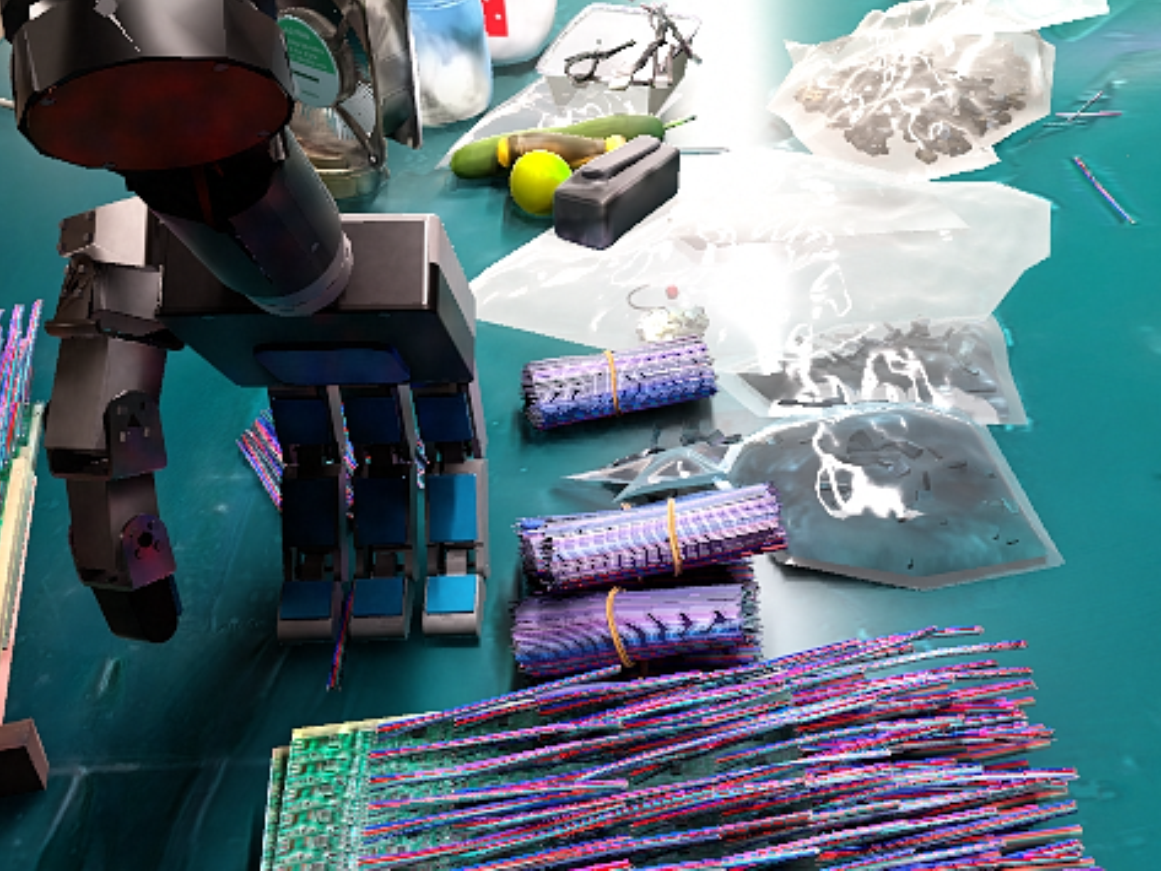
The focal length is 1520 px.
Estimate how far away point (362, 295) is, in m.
0.548
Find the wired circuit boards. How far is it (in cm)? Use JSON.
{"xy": [715, 737], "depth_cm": 56.9}
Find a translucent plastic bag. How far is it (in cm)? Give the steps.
Pixel: (813, 249)
Endpoints: (498, 261), (1040, 261)
Apparent span = 1040 - 498 = 542 px
Real span ≈ 34.7 cm
Depth = focal length × real span / apparent span = 1520 × 34.7 / 542 = 97.3 cm
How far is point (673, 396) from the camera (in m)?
0.821
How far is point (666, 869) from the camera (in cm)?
52.2
